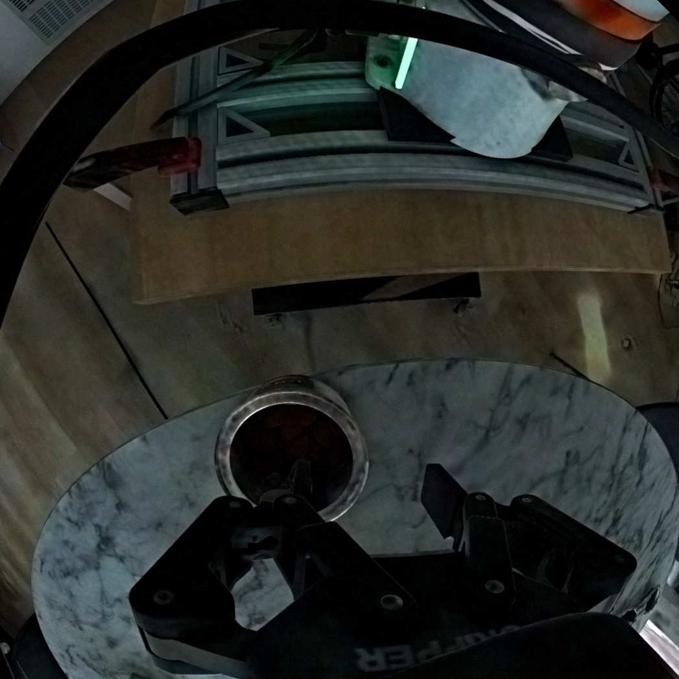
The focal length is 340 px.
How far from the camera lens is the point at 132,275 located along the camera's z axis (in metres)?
0.251

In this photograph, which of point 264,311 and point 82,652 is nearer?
point 82,652

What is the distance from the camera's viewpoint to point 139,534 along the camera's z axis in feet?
0.753

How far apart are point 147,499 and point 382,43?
42.2 cm

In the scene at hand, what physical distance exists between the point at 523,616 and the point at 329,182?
269 millimetres

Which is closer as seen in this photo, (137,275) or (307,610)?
(307,610)

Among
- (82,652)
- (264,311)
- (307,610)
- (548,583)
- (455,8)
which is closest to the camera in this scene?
(307,610)

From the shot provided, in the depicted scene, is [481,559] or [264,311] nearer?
[481,559]

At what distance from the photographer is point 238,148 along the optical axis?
215mm

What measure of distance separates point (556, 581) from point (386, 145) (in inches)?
10.63

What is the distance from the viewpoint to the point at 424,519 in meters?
0.246

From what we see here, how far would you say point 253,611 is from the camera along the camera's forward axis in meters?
0.239

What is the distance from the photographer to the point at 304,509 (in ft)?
0.332

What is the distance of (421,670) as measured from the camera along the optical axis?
0.089 ft

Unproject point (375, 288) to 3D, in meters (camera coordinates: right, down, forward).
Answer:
(0.063, -0.087, 0.584)

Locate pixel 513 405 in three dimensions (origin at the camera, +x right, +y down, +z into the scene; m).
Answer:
(0.140, 0.050, 0.248)

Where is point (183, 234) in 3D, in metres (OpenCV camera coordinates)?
(-0.126, -0.088, 0.253)

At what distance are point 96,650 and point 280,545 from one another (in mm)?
459

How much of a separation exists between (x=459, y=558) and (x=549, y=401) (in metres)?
0.223

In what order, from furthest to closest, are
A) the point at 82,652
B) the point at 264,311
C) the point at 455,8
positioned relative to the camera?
the point at 264,311, the point at 82,652, the point at 455,8

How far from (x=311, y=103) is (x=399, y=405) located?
0.247m

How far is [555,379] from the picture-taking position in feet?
0.820

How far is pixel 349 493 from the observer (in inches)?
7.05
